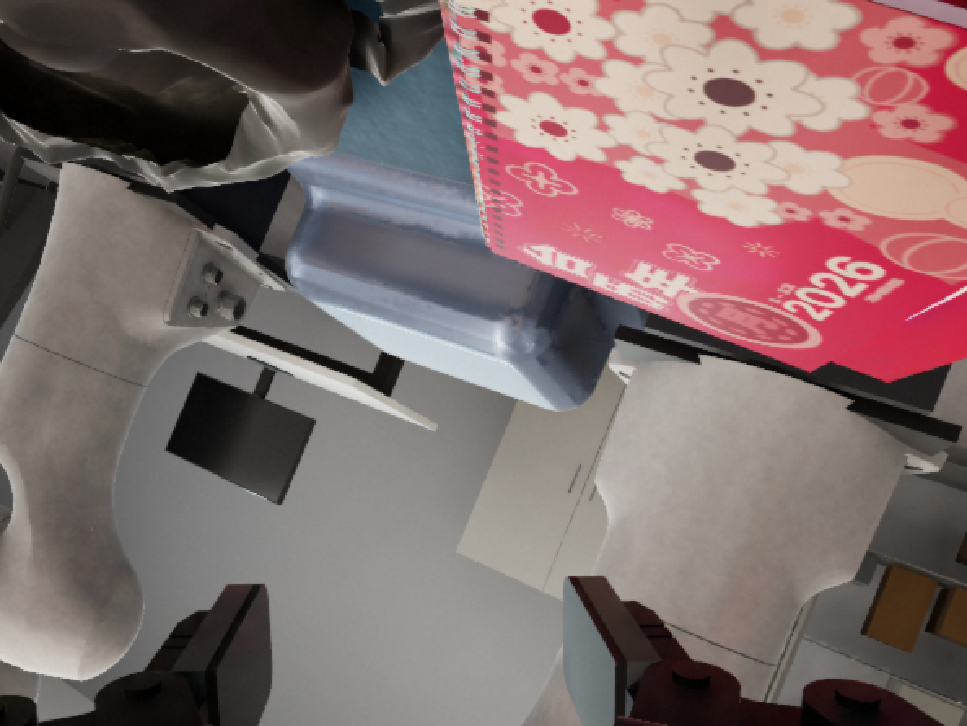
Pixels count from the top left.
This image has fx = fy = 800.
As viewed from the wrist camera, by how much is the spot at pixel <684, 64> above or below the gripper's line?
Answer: Go 10.9 cm up.
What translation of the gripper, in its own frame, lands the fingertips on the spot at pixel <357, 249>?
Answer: You'd move 4.0 cm left, 8.8 cm up and 43.3 cm forward.
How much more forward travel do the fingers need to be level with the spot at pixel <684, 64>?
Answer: 3.8 cm forward.
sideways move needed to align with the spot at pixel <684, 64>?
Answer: Something like 5.5 cm right.
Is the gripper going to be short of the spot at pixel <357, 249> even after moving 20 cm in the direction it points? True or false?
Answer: true
